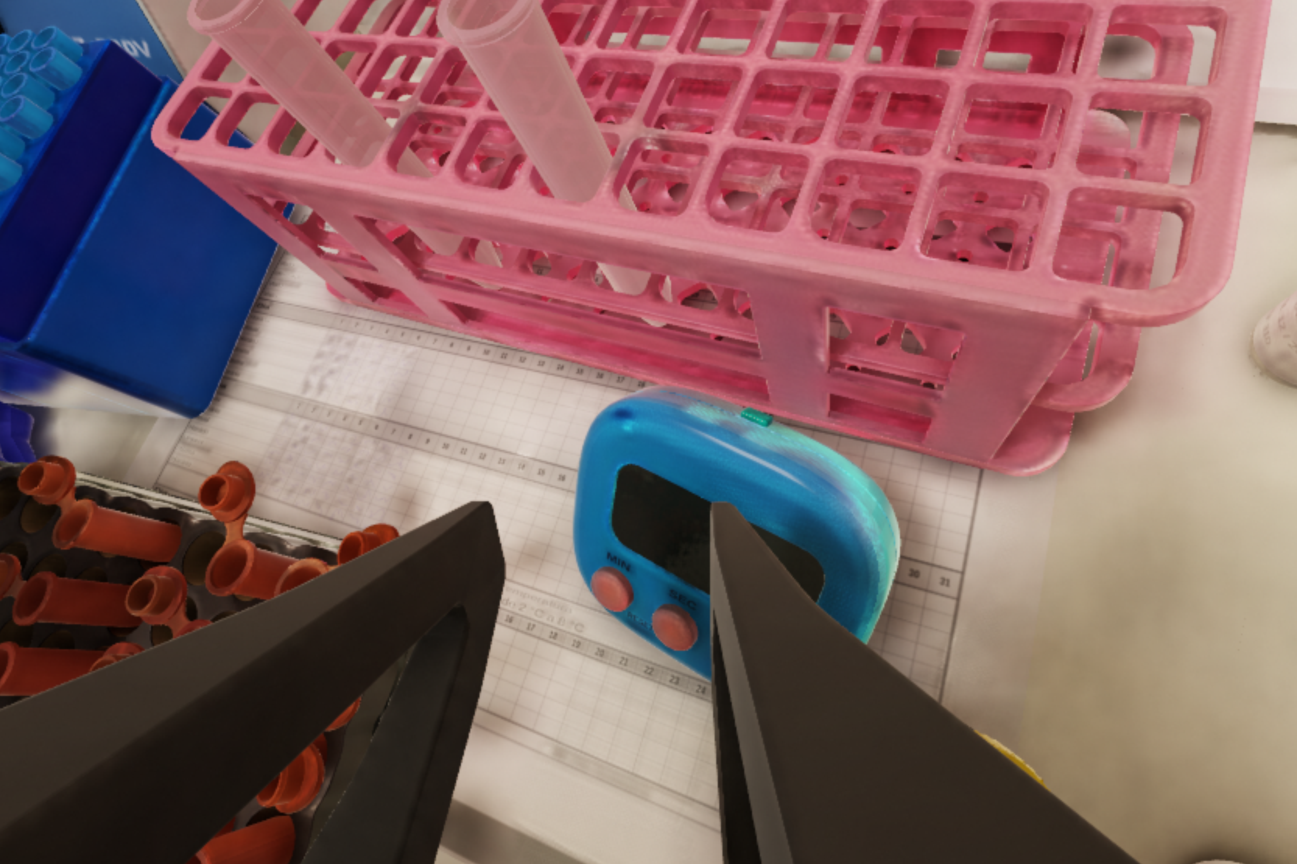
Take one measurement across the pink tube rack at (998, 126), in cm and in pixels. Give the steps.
Actual span ≈ 23.0 cm
Opposite edges: (170, 157), (1248, 157)
Span in pixels = 1248 - 170 = 1078 px
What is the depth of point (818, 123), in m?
0.15
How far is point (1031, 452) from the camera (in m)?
0.14
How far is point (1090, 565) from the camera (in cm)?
13.5
